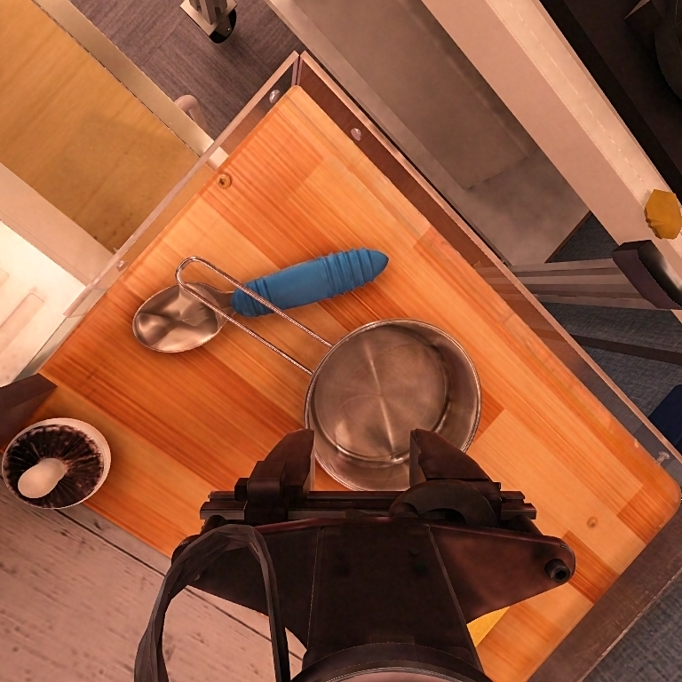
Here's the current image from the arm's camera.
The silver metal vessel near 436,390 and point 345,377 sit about 59 millimeters from each other.
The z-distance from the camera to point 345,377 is 226 millimeters.
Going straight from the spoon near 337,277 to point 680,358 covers 414 millimeters.
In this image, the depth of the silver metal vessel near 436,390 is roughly 238 millimeters.
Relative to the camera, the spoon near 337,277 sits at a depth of 203 millimeters.
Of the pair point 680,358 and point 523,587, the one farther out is point 680,358.
